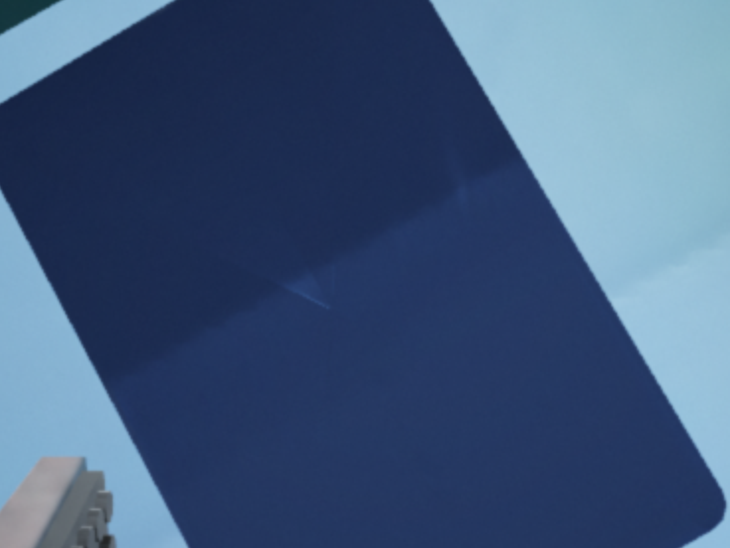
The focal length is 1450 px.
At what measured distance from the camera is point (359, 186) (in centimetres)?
65.1

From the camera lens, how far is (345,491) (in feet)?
2.083

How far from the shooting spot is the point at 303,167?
0.656m

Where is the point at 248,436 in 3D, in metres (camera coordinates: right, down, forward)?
(-0.052, 0.072, 0.645)

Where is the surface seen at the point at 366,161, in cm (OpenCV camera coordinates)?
(0.1, -5.1, 65.2)

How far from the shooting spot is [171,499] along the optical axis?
2.123 ft

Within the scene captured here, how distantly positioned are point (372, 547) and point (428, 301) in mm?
110

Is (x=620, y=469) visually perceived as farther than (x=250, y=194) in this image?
No

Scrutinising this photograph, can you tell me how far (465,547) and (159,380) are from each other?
0.156 meters

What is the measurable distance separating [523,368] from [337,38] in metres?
0.172

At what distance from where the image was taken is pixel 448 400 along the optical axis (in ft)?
2.076

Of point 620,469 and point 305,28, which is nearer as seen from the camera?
point 620,469

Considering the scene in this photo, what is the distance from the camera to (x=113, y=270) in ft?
2.179

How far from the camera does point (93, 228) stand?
26.30 inches

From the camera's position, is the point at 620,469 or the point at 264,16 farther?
the point at 264,16

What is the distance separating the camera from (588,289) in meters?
0.629

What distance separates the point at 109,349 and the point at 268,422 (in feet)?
0.264
